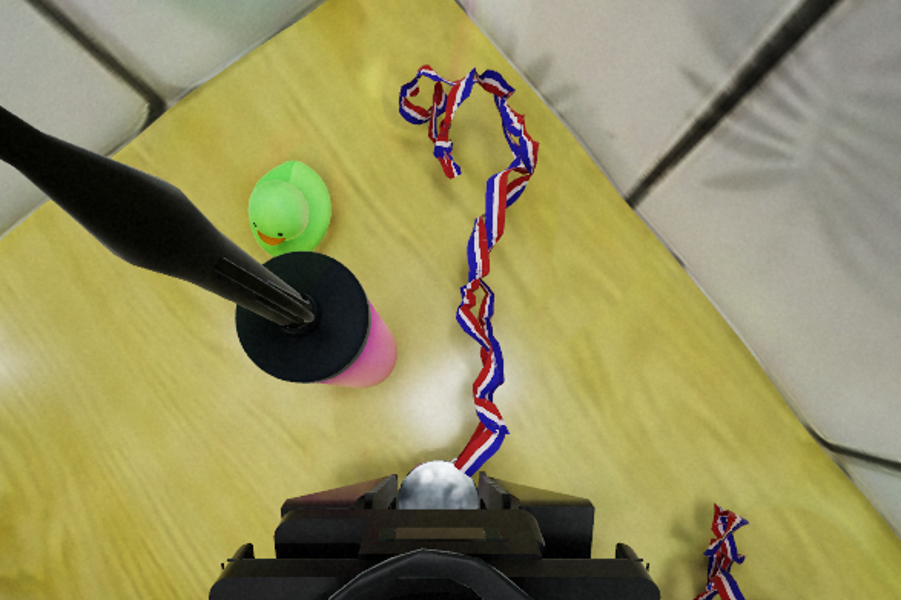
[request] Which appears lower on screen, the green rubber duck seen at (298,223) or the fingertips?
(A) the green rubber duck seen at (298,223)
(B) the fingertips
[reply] B
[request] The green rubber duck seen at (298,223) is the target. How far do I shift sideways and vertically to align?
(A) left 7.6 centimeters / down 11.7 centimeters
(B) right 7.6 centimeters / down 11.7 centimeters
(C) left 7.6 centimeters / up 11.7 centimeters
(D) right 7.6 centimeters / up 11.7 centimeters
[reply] C
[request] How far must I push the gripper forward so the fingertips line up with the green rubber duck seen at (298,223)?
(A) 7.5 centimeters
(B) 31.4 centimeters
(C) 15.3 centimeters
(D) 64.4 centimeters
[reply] A
